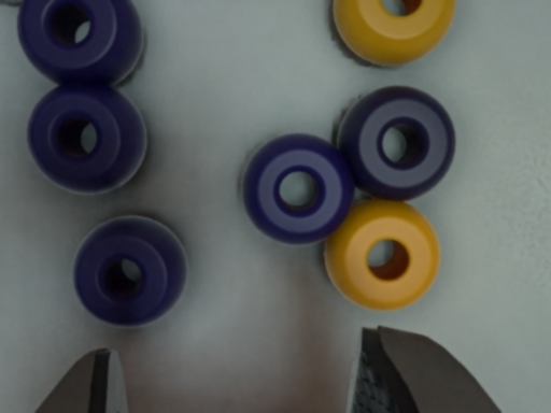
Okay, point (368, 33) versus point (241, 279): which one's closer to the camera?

point (368, 33)

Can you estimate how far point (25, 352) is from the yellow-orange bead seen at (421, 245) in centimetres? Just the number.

11.9

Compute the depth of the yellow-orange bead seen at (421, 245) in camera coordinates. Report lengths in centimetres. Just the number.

13.6

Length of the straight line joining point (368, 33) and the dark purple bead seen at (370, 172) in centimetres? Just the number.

3.5

